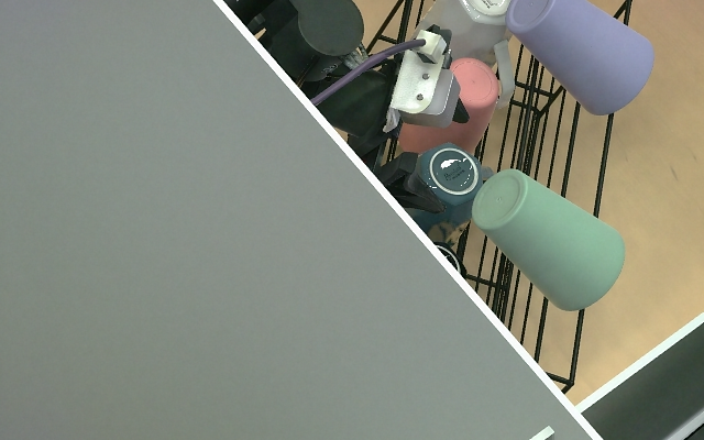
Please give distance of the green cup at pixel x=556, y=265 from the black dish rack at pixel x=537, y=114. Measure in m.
0.43 meters
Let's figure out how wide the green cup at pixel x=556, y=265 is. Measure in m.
0.08 meters or so.
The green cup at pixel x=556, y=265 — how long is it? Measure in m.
Estimated 0.15 meters.
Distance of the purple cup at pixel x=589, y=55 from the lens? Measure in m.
Around 2.38 meters.
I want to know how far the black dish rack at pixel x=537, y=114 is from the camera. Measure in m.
It's 2.68 meters away.
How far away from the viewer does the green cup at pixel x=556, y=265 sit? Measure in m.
The green cup at pixel x=556, y=265 sits about 2.28 meters away.
